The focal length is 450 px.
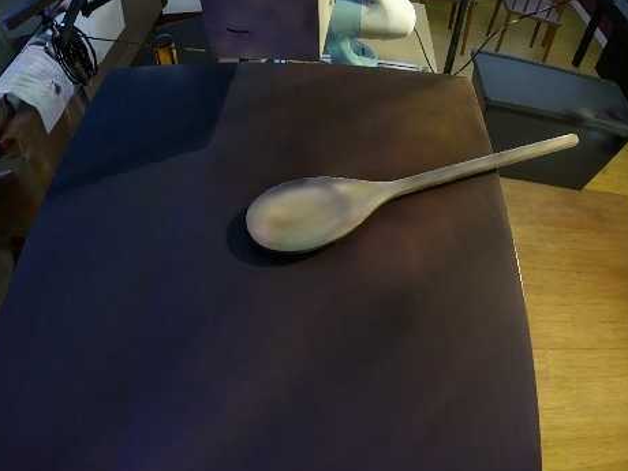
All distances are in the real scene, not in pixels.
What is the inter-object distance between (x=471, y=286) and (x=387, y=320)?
0.210 ft

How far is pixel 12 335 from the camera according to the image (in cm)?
25.5

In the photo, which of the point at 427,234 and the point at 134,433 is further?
the point at 427,234

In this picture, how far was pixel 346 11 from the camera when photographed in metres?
0.88

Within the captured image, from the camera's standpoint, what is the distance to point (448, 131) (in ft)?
1.20

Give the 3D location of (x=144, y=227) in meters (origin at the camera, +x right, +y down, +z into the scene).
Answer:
(-0.121, -0.007, 0.305)

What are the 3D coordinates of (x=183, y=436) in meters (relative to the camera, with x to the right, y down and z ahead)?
(-0.073, 0.112, 0.226)

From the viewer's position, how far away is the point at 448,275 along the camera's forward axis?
0.29 meters

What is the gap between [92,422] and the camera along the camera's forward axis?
0.23 m

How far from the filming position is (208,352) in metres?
0.26

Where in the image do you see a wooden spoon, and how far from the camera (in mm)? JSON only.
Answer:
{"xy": [269, 225], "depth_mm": 298}

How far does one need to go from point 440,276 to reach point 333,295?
2.84 inches

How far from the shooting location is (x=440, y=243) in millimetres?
301

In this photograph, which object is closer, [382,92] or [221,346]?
[221,346]

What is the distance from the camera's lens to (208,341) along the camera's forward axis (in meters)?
0.26

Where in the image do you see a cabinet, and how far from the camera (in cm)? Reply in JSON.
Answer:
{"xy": [213, 441], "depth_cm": 22.6}

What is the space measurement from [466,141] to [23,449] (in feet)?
1.31

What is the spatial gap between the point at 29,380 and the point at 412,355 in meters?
0.24

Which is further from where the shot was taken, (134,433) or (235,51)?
(235,51)
